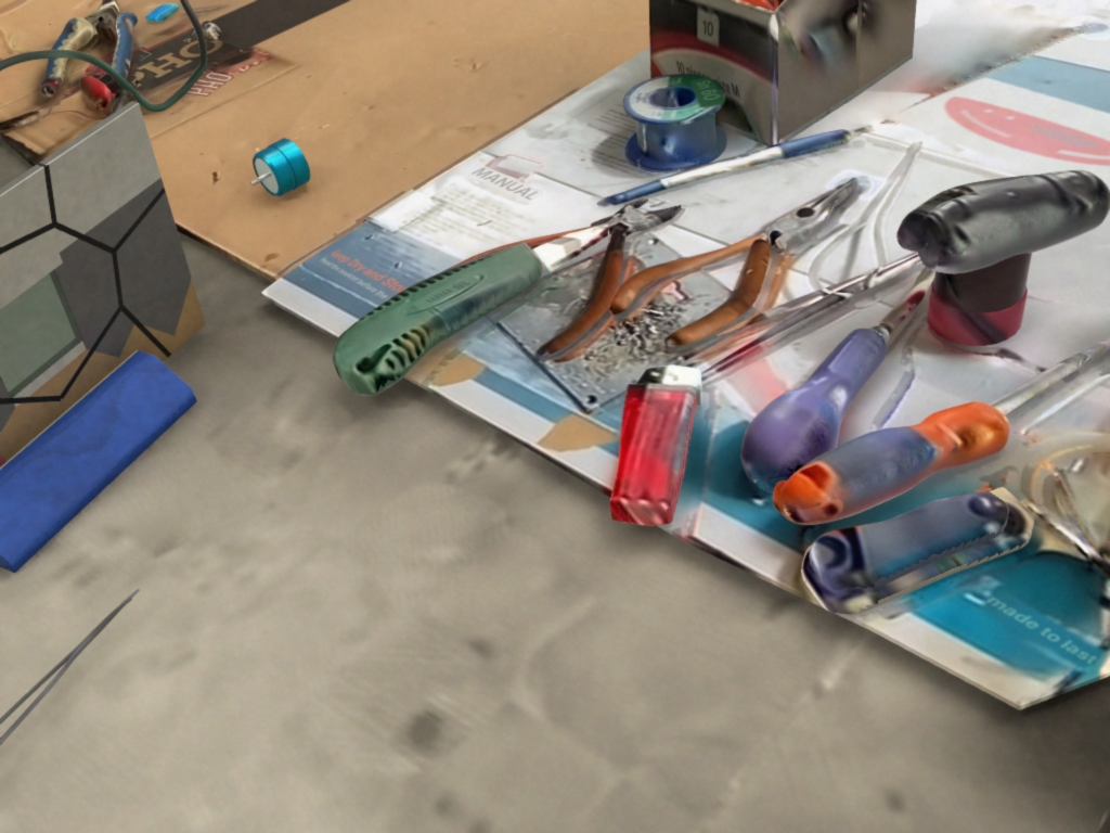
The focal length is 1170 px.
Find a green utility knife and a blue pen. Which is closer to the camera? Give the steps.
Green utility knife: pixel (408, 320), depth: about 51.5 cm
Blue pen: pixel (736, 164), depth: about 60.3 cm
Comparison: 51.5 < 60.3
Closer: green utility knife
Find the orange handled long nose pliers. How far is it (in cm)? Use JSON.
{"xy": [802, 219], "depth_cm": 55.6}
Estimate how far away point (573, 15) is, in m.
0.786
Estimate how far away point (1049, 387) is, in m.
0.459
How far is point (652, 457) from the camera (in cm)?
44.0
